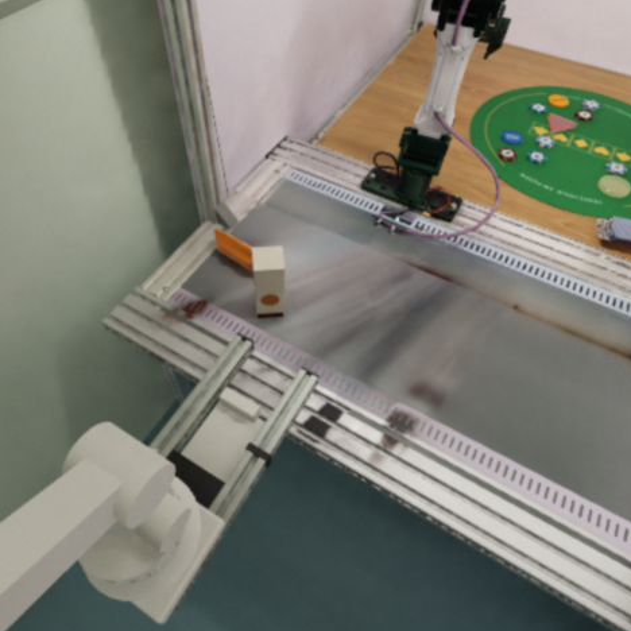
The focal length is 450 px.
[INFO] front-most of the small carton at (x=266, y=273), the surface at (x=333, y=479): small carton at (x=266, y=273)
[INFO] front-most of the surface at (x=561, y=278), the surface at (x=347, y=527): surface at (x=561, y=278)
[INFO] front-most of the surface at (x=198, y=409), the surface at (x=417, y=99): surface at (x=198, y=409)
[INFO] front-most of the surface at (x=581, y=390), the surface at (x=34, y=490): surface at (x=581, y=390)
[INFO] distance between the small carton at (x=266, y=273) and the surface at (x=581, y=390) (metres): 0.516
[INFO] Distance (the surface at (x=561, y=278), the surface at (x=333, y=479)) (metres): 0.847
